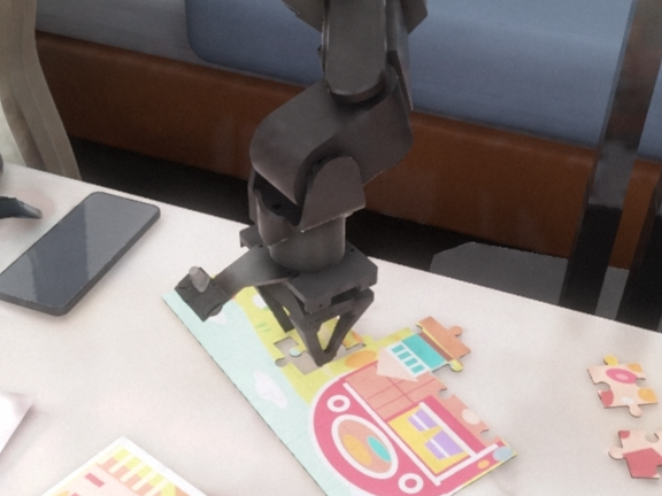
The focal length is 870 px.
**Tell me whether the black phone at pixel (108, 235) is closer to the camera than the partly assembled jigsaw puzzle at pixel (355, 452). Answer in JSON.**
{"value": false}

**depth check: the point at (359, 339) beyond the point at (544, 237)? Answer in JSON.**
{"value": false}

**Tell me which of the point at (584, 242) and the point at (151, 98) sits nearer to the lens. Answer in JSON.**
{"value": "point at (584, 242)"}

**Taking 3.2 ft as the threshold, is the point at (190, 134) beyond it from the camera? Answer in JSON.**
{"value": true}

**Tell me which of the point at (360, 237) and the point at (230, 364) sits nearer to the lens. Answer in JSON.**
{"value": "point at (230, 364)"}

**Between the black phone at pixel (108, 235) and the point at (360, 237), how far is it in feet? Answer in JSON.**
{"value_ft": 4.2}

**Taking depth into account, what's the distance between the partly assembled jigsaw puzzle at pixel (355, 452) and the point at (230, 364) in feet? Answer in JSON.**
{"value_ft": 0.5}

